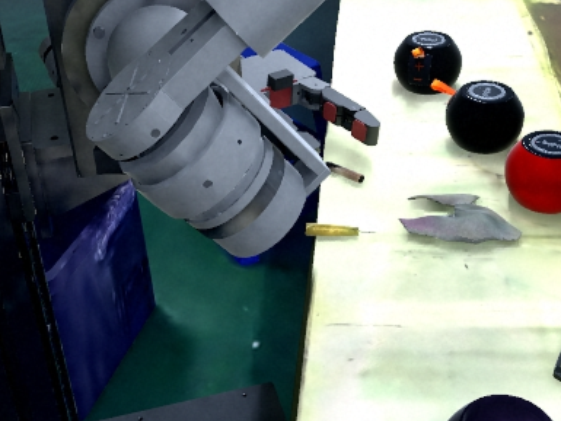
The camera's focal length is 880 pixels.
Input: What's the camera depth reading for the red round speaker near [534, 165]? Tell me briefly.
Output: Roughly 1.28 m from the viewpoint.
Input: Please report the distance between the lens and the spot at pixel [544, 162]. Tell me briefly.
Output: About 1.27 m from the camera.
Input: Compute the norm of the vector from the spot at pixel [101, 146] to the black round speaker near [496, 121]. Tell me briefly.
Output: Close to 0.96 m.
